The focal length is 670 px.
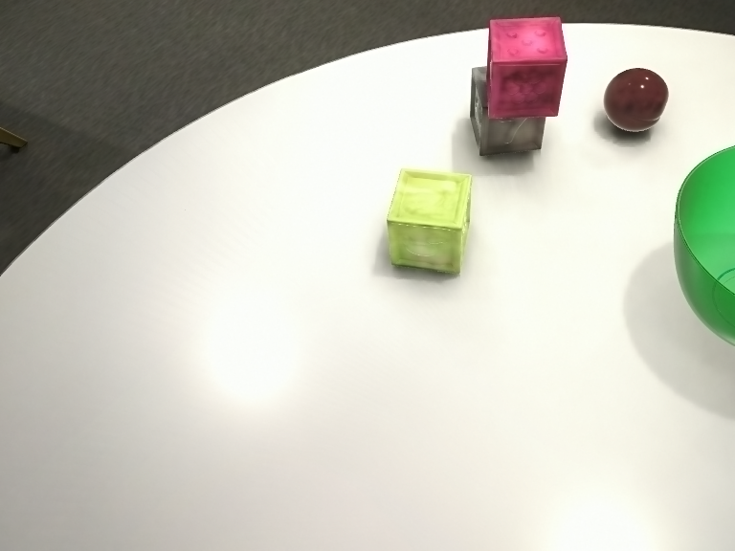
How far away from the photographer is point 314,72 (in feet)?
2.231

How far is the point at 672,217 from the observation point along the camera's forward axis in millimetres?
527

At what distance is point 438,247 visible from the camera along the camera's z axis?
1.628 ft

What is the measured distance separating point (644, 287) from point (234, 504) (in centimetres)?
32.2

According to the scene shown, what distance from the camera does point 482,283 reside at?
0.506 meters

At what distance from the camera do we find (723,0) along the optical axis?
192.5 centimetres

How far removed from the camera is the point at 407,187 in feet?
1.644

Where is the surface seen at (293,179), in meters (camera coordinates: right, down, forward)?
(-0.065, -0.084, 0.591)

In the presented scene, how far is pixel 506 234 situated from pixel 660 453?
196mm

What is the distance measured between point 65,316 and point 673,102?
54.8cm

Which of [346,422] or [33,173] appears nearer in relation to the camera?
[346,422]

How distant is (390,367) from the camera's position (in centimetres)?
47.0

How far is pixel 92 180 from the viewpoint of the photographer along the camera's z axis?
1.704 m

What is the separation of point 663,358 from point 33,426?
43.4cm

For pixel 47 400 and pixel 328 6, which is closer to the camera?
pixel 47 400

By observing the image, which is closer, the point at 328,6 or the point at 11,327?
the point at 11,327

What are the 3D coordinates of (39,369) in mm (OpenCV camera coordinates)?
(-241, 69, 496)
